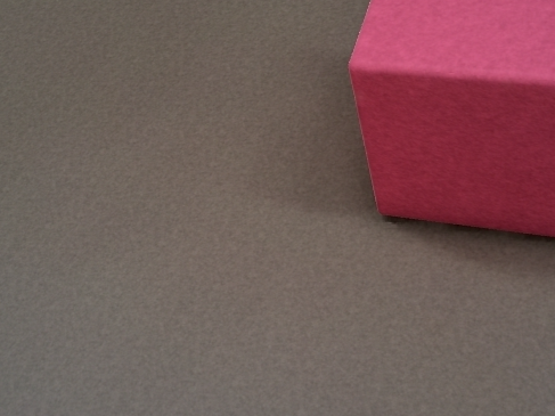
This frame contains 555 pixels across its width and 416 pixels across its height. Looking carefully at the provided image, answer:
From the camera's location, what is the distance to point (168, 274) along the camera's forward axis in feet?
0.865

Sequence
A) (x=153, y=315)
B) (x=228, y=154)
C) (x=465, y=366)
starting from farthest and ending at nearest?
1. (x=228, y=154)
2. (x=153, y=315)
3. (x=465, y=366)

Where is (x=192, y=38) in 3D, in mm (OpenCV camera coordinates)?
(-31, -61, 323)

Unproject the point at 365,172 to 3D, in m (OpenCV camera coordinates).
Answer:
(0.026, -0.011, 0.271)

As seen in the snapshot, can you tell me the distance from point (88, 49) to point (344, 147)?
0.113 m

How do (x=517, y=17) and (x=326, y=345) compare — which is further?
(x=326, y=345)

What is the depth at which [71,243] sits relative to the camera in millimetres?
278

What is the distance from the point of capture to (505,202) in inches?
9.27

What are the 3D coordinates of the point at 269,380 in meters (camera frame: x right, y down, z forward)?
(-0.002, 0.045, 0.237)

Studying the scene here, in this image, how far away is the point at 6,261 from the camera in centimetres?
27.9

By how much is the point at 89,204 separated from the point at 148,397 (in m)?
0.073

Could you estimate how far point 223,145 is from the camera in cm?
28.9

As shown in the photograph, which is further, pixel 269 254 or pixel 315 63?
pixel 315 63

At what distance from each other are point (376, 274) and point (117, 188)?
0.091 meters

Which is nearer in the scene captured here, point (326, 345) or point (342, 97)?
point (326, 345)

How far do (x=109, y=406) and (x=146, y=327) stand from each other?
0.024 meters

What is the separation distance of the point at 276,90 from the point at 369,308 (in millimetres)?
90

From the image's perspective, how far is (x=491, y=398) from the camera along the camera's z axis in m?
0.222

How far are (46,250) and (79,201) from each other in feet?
0.065

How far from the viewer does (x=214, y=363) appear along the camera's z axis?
24.3 cm

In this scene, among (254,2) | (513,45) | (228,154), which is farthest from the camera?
(254,2)

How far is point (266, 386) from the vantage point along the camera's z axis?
0.774 ft

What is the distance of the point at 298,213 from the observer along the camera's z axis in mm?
267
